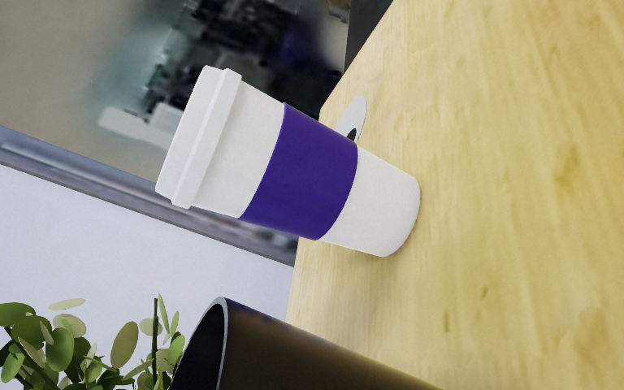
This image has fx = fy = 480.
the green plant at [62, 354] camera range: 176 millimeters
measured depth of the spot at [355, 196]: 310 millimeters
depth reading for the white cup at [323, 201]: 304 millimeters
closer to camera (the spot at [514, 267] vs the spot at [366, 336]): the spot at [514, 267]
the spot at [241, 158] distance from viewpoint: 283 millimeters
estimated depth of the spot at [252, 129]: 285 millimeters
